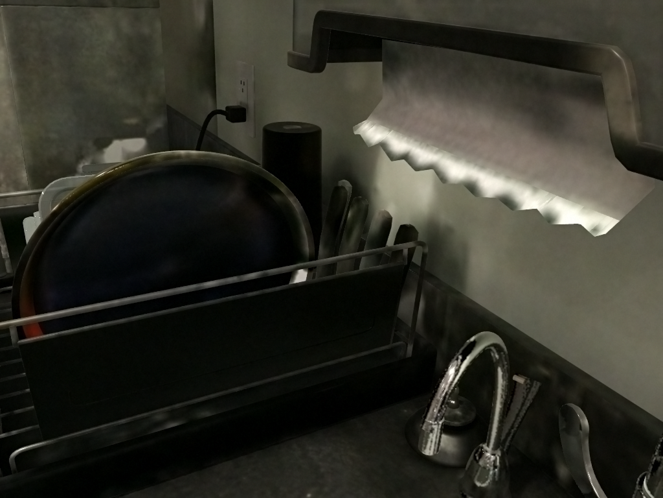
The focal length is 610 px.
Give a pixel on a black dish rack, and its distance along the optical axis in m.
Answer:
(78, 391), 0.436 m

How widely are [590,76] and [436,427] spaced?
0.750 feet

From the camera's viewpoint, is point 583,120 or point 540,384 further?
point 540,384

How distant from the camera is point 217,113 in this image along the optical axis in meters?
1.00

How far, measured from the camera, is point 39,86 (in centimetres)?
70.9

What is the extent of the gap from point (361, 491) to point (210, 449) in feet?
0.42

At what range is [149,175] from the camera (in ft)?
1.40

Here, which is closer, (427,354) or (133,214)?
(133,214)

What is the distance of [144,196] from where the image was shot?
0.44 meters

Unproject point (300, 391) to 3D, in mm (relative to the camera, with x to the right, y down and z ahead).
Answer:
(-27, 126, 540)

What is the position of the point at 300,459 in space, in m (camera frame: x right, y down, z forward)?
(-0.026, 0.181, 0.526)

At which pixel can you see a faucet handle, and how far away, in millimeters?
[583, 469], 423 millimeters

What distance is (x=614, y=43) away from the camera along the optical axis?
21.4cm

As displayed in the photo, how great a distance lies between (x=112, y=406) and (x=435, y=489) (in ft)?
0.87

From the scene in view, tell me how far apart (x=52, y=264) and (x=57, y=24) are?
39.5cm

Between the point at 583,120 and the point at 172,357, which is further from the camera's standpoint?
the point at 172,357

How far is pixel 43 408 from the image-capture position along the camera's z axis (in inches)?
16.87

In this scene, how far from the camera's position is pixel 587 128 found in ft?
0.89

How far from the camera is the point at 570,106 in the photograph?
27.5 cm
